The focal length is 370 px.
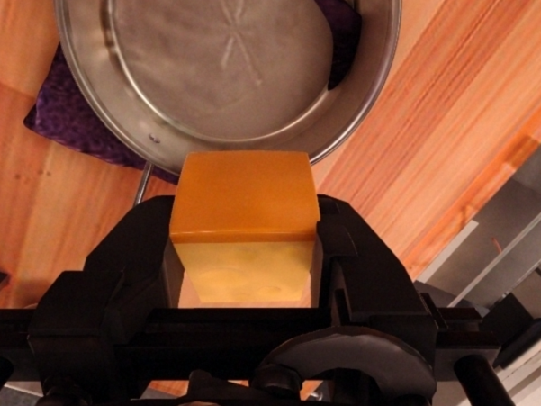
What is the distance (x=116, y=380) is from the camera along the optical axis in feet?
0.232

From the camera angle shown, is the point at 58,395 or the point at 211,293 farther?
the point at 211,293

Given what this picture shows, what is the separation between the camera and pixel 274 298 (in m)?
0.137

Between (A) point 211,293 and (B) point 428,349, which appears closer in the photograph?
(B) point 428,349

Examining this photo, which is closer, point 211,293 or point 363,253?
point 363,253

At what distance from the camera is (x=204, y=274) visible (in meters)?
0.117

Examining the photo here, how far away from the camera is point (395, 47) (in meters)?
0.113

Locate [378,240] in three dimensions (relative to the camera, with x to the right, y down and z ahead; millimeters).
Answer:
(25, 9, 85)

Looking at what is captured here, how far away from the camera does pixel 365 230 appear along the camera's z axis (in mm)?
89

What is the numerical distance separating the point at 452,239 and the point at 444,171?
0.140ft

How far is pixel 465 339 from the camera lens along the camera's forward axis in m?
0.071

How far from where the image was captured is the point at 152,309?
0.252 ft

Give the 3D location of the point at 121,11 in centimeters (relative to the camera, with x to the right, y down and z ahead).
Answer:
(-5.2, -6.7, 12.7)

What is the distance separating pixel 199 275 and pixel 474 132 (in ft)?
0.457

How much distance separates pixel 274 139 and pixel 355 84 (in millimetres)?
38

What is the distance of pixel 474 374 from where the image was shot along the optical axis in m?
0.067

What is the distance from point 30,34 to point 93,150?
0.051 m
